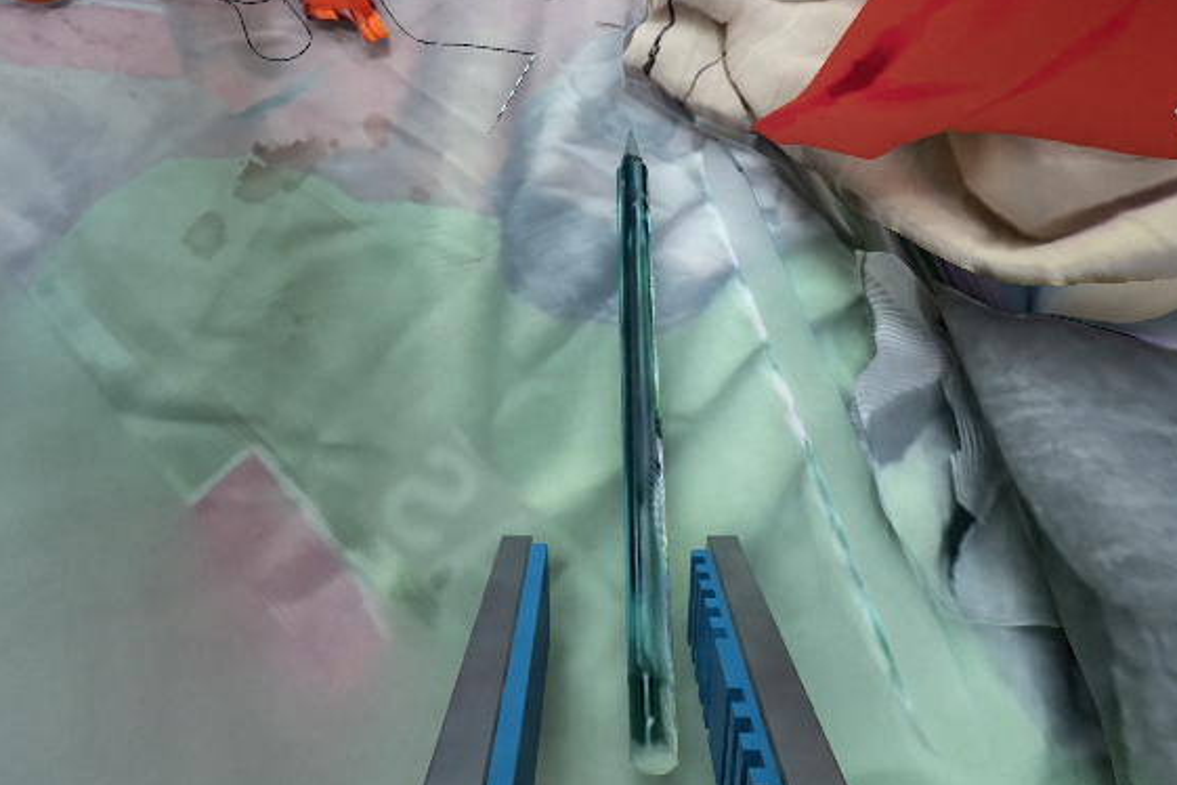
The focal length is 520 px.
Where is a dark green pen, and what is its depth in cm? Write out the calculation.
Position in the image: (647, 519)
Endpoints: (623, 159), (655, 774)
Apparent size = √((655 − 623)² + (774 − 159)²) = 616 px
Real size ≈ 13.1 cm
Distance = focal length × real size ÷ apparent size = 520 × 13.1 ÷ 616 = 11.1 cm
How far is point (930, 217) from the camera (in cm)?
11.2
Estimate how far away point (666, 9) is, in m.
0.166
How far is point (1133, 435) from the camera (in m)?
0.096
